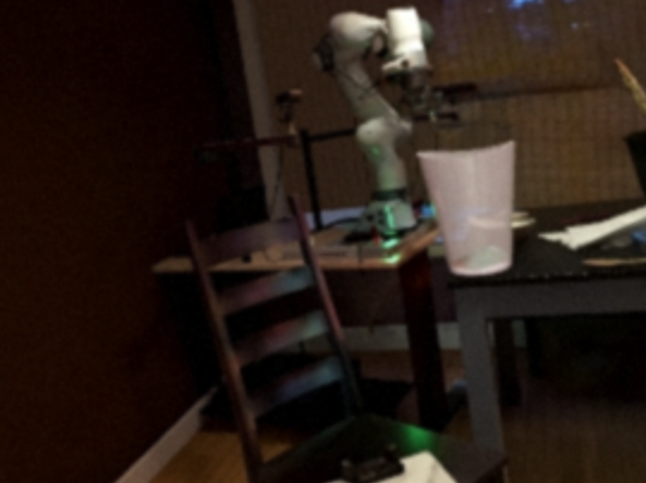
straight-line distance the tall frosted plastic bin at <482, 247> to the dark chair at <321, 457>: 0.67 m.
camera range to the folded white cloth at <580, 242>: 1.97 m.
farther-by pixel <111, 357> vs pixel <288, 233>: 0.61 m.
